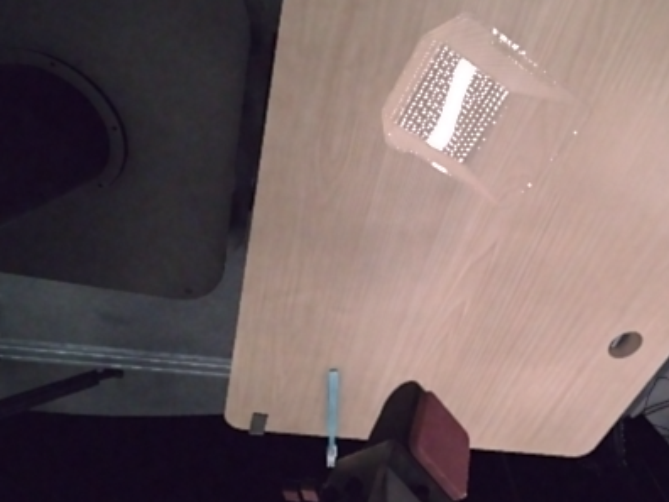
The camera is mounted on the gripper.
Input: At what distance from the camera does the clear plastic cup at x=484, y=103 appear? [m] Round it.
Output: Close to 0.30 m.
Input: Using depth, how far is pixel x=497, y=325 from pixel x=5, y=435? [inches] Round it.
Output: About 65 in.
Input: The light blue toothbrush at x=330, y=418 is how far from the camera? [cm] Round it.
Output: Its depth is about 52 cm.
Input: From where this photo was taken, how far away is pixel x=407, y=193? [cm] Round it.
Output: It's roughly 36 cm from the lens.
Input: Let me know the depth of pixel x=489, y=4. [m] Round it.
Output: 0.27 m, roughly.
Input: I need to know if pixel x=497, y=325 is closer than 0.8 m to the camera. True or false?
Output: true
